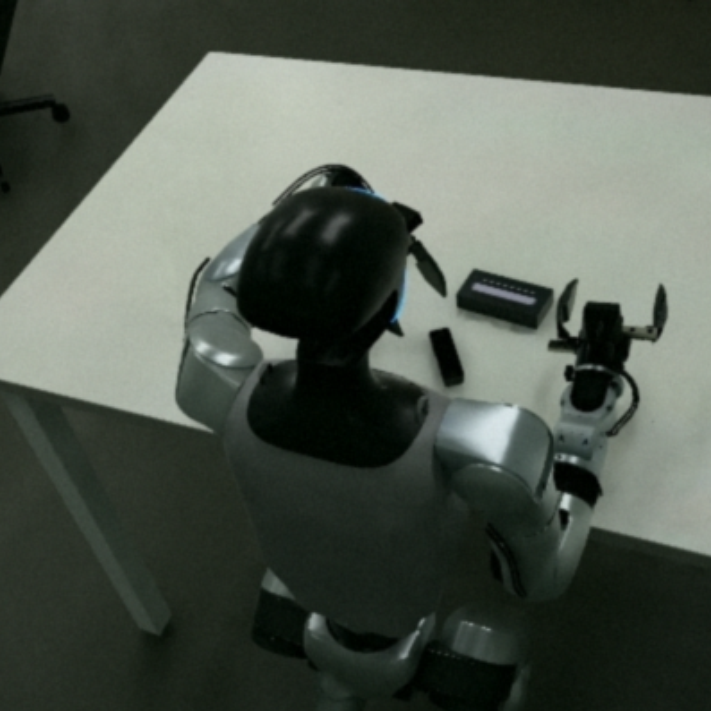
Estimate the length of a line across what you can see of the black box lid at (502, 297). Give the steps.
Real size: about 11.5 cm
Edges: (461, 286), (547, 310)
Size in pixels = sqrt((547 - 461)^2 + (310 - 286)^2) = 89 px
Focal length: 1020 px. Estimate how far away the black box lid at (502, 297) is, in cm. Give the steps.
Distance from the camera = focal length * real size / size in pixels = 1020 * 11.5 / 89 = 131.8 cm
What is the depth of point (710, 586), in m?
1.873
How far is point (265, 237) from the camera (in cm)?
73.4
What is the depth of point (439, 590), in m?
0.964
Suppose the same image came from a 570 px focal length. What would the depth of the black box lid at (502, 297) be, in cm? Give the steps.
Distance from the camera = focal length * real size / size in pixels = 570 * 11.5 / 89 = 73.7 cm
